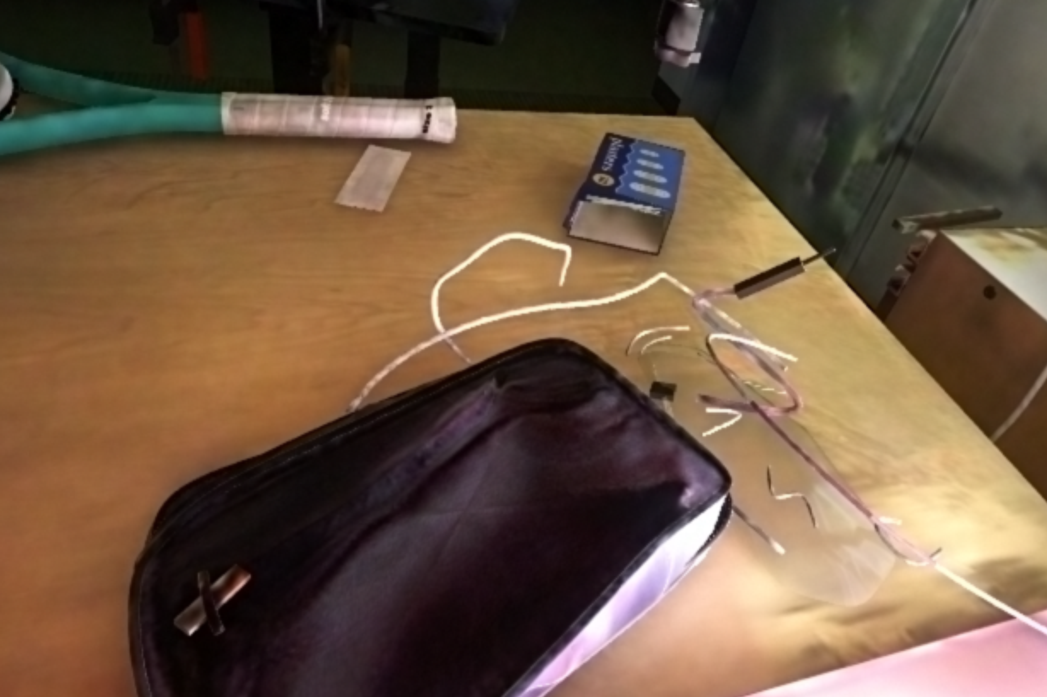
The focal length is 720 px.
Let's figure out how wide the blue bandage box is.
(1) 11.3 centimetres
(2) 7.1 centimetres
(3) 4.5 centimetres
(2) 7.1 centimetres
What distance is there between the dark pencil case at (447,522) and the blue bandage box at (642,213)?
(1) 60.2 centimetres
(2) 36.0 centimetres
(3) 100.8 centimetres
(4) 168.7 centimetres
(2) 36.0 centimetres
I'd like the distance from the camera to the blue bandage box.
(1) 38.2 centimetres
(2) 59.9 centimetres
(2) 59.9 centimetres
